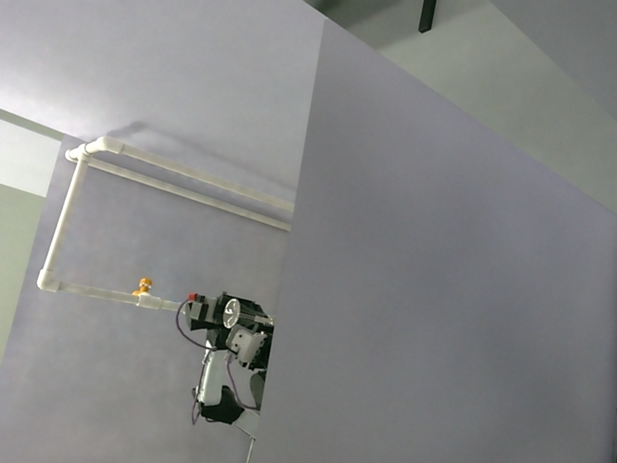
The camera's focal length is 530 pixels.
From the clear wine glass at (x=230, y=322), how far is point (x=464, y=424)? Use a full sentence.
The distance separating the clear wine glass at (x=230, y=322) and point (x=464, y=424) is roughly 0.58 m.
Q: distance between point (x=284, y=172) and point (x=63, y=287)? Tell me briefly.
From point (x=284, y=172) to point (x=63, y=287) it is 0.66 m.
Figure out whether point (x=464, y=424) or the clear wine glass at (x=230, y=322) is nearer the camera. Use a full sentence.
In the comparison between the clear wine glass at (x=230, y=322) and point (x=464, y=424), the closer to the camera is point (x=464, y=424).
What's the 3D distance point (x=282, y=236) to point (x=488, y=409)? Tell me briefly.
Between point (x=282, y=236) and point (x=488, y=409), the distance is 1.33 m.
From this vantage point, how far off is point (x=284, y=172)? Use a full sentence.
The distance between the camera and point (x=284, y=172) comes out to 1.43 m.
